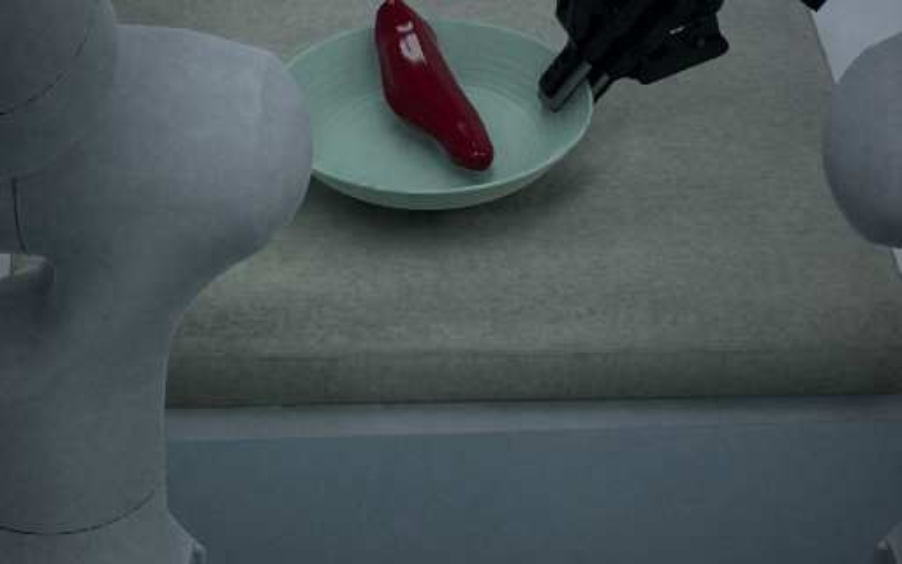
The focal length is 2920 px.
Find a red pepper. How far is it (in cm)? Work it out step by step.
Location: (416, 90)
Edges: (391, 109), (454, 75)
Size in the image = √((454 - 391)² + (109 - 75)²) = 72 px
Real size ≈ 4.3 cm
Distance = focal length · real size / size in the image = 2920 · 4.3 / 72 = 174.4 cm
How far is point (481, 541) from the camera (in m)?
2.739
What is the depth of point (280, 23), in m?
1.911
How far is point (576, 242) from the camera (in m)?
1.705
